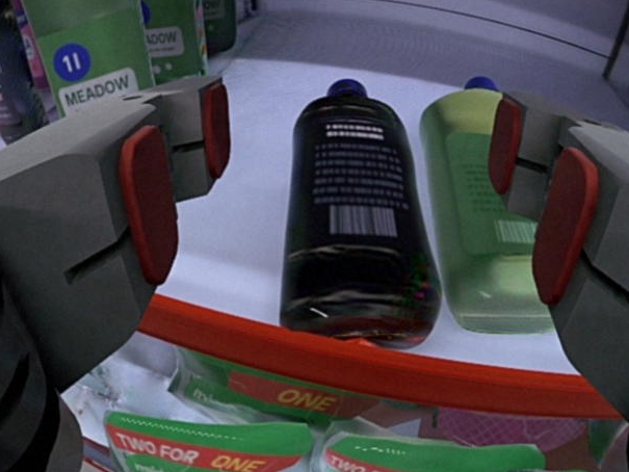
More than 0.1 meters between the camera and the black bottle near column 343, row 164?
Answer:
yes
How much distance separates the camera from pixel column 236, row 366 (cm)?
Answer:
about 29.6 centimeters
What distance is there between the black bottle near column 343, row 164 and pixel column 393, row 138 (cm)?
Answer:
about 3.9 centimeters
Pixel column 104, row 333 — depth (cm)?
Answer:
about 5.9 centimeters
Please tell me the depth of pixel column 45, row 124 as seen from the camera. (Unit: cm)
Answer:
about 28.5 centimeters
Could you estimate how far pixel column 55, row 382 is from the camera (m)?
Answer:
about 0.051 meters
